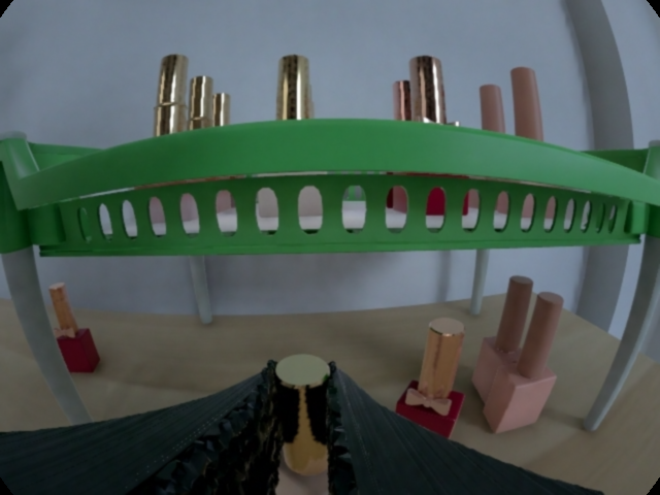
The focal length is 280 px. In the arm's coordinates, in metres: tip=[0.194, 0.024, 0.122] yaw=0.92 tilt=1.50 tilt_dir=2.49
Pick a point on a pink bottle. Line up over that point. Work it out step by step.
Pink bottle: pixel (510, 400)
Spot straight below the gripper: (311, 436)
Offset right in the picture: about 0.102 m
Offset up in the picture: about 0.021 m
Picture right, in the arm's axes = (cos(yaw), sin(yaw)) = (cos(0.92), sin(0.92)) = (0.606, 0.796)
Picture up, in the arm's axes = (-sin(yaw), cos(yaw)) = (-0.796, 0.606)
Move = offset right * picture right + offset up * picture up = 0.102 * (0.606, 0.796) + 0.021 * (-0.796, 0.606) = (0.045, 0.094) m
Target = tip + move = (0.194, 0.024) + (0.045, 0.094) = (0.239, 0.118) m
Distance to move = sqrt(0.045^2 + 0.094^2) = 0.104 m
Already lined up (within 0.02 m)? 0.104 >= 0.02, so no
